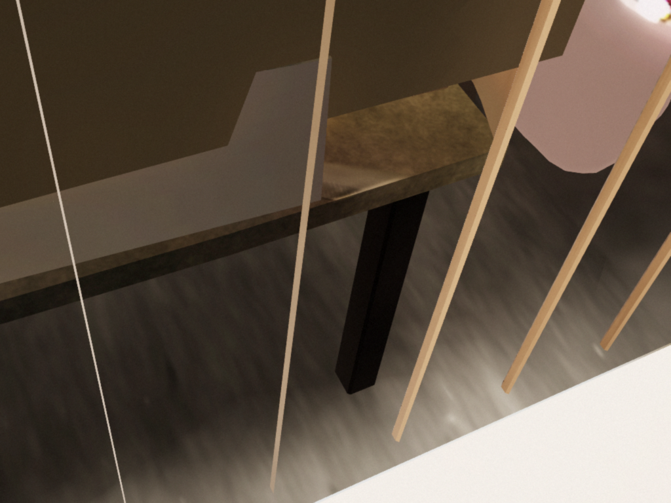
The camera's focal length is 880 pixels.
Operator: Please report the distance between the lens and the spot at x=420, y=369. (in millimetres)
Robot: 1148
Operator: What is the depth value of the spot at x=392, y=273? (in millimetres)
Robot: 1119
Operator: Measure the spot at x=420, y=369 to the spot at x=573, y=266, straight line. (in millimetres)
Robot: 238
